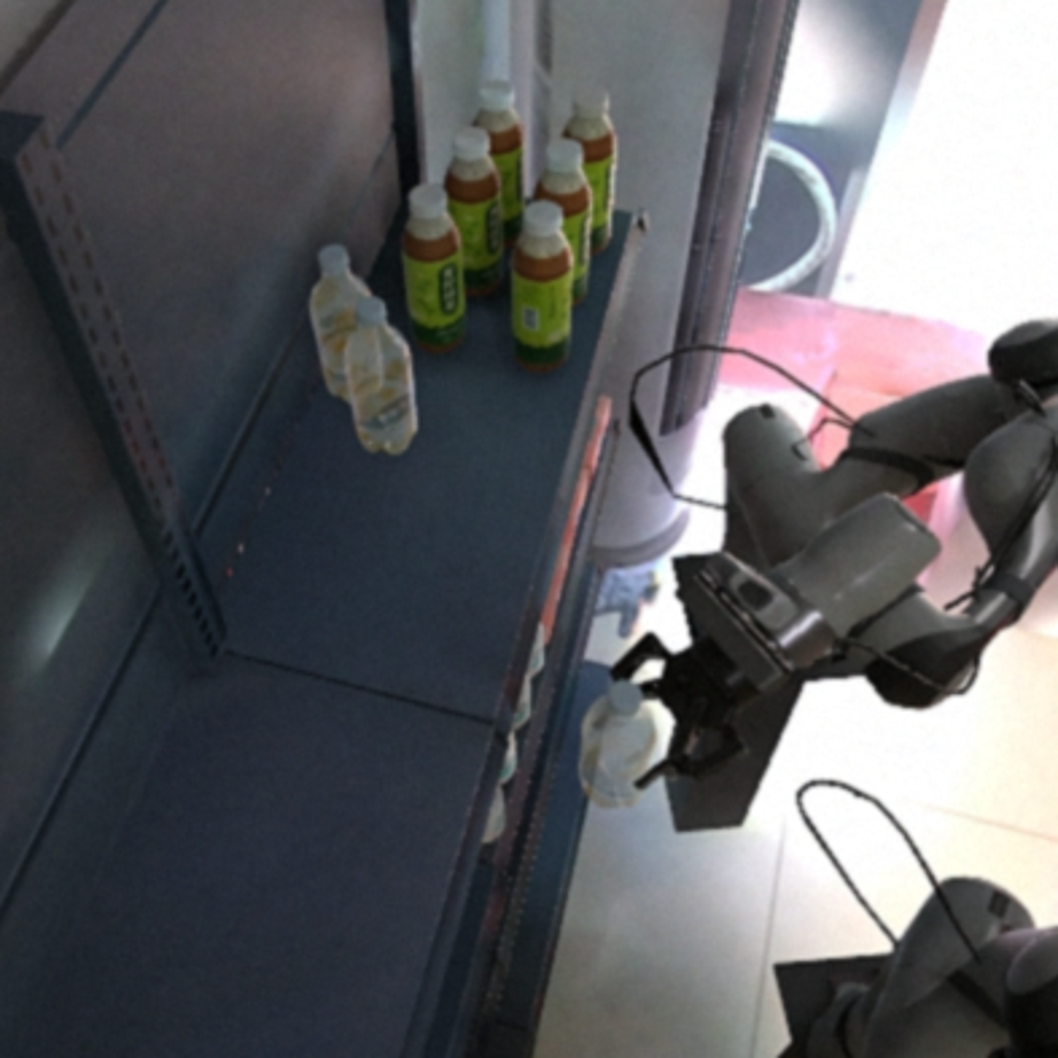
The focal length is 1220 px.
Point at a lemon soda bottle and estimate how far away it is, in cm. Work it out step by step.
Pixel: (628, 757)
Opposite edges: (582, 750), (653, 756)
Apparent size = sqrt((653 - 582)^2 + (756 - 750)^2) = 71 px
True size ≈ 6.5 cm
Depth = focal length * true size / apparent size = 1220 * 6.5 / 71 = 111.7 cm
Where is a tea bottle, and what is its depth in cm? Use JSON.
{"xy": [547, 302], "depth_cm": 127.4}
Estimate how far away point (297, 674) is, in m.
1.17
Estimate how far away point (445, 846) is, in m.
1.06
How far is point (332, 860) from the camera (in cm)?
106.0
